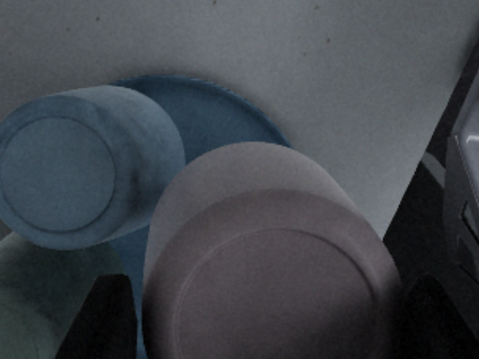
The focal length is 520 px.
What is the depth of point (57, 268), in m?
0.219
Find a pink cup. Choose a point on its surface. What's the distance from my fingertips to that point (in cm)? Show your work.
Where the fingertips would meet: at (273, 300), depth ≈ 11.1 cm
Pink cup: at (268, 347), depth ≈ 10.6 cm
Forward = object depth - fingertip depth = 10.6 - 11.1 = -0.5 cm
Right of the fingertips ≈ -0.1 cm
Down from the fingertips ≈ 0.9 cm
Total distance = sqrt(forward^2 + right^2 + down^2) = sqrt((-0.5)^2 + (-0.1)^2 + 0.9^2) = 1.0 cm
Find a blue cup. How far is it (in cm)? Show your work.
Position in the image: (41, 147)
Edges: (62, 91), (106, 240)
Size in pixels = sqrt((106 - 62)^2 + (240 - 91)^2) = 155 px
Real size ≈ 5.6 cm
Depth = focal length * real size / size in pixels = 520 * 5.6 / 155 = 18.8 cm
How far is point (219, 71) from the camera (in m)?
0.314
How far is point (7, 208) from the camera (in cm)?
18.3
